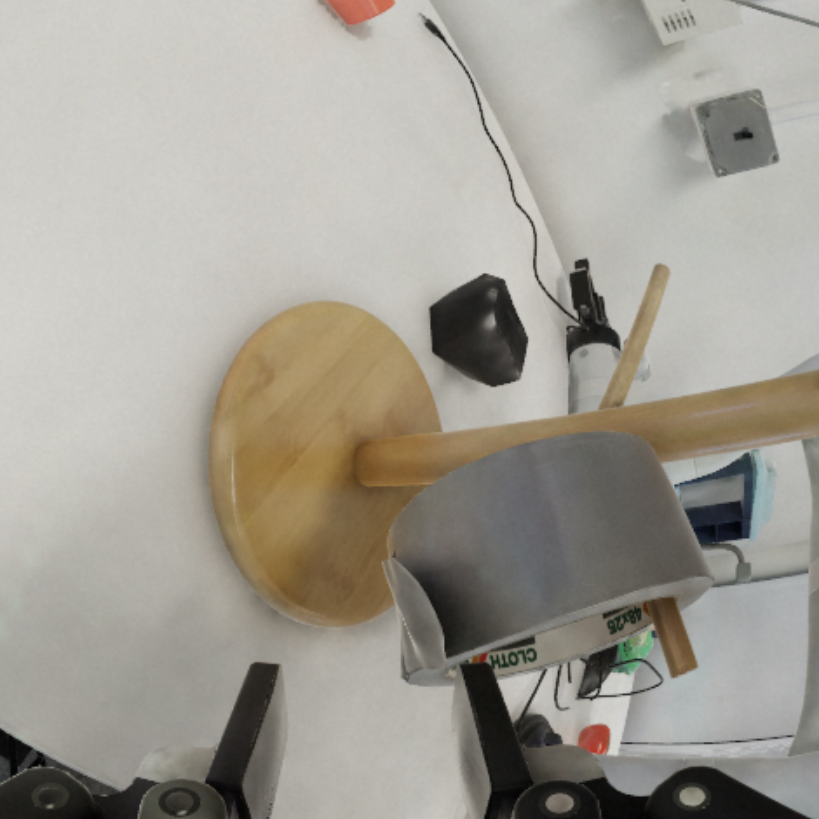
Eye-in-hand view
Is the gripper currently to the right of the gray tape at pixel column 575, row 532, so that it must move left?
Nope
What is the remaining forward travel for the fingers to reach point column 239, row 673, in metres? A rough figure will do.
Point column 239, row 673 is 0.08 m ahead.
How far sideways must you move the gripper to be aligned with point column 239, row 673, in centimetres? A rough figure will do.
From here, 6 cm to the left.
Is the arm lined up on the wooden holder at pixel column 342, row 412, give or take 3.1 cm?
Nope
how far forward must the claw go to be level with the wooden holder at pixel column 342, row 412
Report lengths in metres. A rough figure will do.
0.14 m forward.
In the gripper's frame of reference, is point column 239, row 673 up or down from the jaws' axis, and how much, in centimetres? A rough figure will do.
Move the gripper 5 cm down.
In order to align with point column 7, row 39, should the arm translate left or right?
Left, judging by the image.
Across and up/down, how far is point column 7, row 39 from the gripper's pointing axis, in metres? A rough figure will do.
Shift 0.15 m to the left and 0.21 m up.
